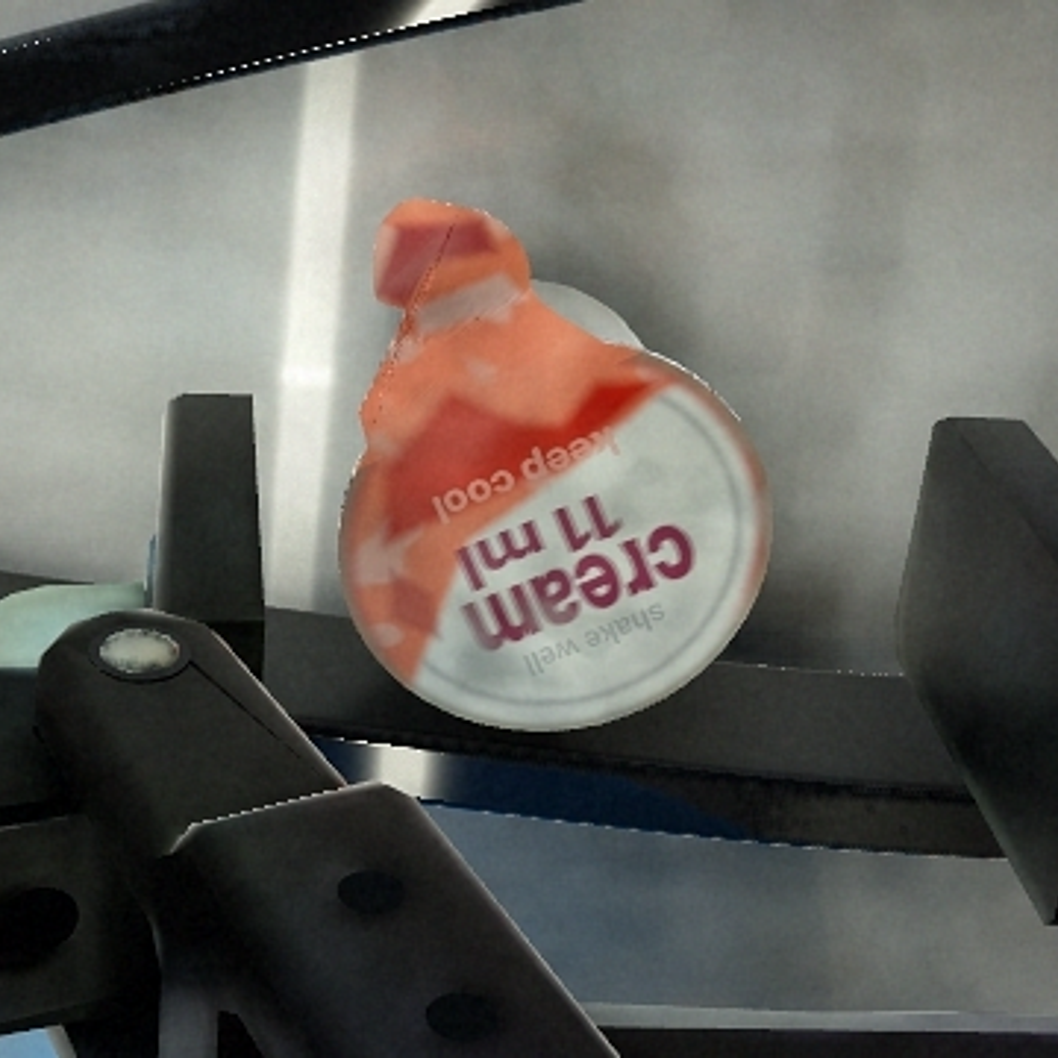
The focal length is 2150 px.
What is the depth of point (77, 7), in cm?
16.0
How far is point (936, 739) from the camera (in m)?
0.190
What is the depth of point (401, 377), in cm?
16.6
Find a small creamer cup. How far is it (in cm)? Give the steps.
Location: (539, 548)
Edges: (529, 731), (585, 294)
Size in pixels = √((585 - 529)² + (731 - 294)²) = 441 px
Physical size ≈ 3.8 cm
Depth = focal length · physical size / size in pixels = 2150 · 3.8 / 441 = 18.5 cm
